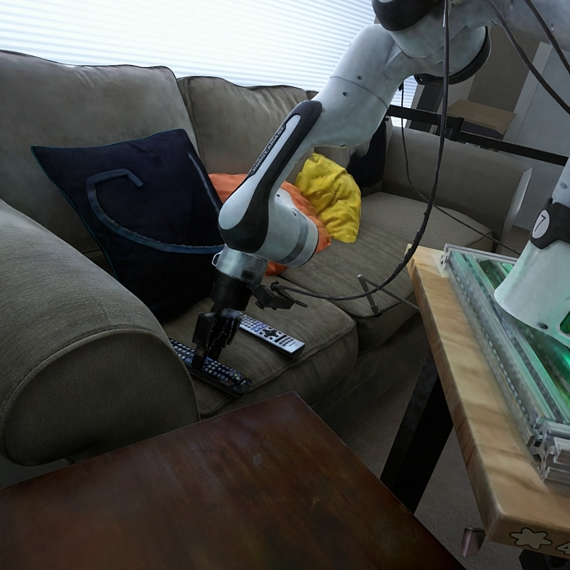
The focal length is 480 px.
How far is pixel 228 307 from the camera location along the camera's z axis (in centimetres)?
87.1

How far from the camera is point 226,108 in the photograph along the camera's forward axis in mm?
1463

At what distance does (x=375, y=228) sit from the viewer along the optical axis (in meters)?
1.712

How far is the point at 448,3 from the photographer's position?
1.842ft

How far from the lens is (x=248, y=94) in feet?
5.090

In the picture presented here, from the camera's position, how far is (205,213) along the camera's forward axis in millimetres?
1112

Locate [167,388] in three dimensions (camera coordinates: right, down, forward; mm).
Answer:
(-165, 145, 672)

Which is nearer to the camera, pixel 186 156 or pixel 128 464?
pixel 128 464

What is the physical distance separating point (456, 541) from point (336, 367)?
0.546m

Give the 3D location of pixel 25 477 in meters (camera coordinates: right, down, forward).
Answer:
(-0.418, 0.310, 0.774)

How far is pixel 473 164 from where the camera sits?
2049 mm

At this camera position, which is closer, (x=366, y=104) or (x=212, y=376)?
(x=366, y=104)

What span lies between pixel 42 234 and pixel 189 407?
1.121 feet

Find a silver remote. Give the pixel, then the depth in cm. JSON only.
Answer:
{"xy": [279, 340], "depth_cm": 101.3}

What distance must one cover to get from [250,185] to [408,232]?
3.879 ft

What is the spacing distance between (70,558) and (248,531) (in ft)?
0.544

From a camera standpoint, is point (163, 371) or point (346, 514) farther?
point (163, 371)

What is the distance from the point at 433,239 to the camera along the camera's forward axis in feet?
5.846
